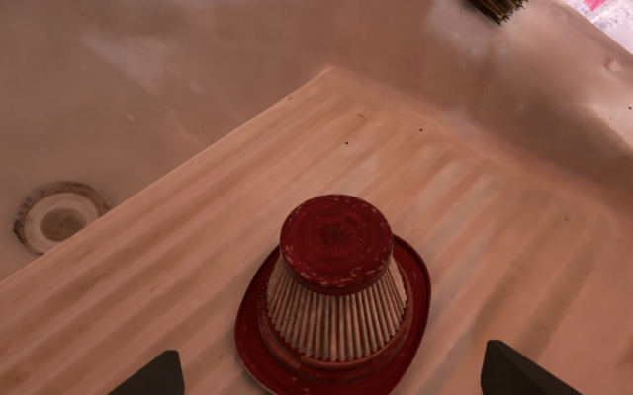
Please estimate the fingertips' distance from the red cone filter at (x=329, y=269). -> 6.3 cm.
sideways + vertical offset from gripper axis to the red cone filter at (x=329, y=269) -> Right: 0.1 cm; down: 1.3 cm.
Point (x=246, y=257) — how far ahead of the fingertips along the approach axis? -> 13.5 cm.
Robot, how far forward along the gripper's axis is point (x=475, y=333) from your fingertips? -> 9.4 cm.
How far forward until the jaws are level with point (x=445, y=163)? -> 20.2 cm.
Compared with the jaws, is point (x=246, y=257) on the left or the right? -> Left.
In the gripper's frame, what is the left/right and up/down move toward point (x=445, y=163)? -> Right: 8.2 cm; down: 1.9 cm.
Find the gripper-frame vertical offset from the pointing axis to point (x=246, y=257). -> Down: 5.4 cm.
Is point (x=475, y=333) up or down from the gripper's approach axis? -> Down.
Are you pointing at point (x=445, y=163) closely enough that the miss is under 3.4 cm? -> No.
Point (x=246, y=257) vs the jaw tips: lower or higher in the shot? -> Higher.
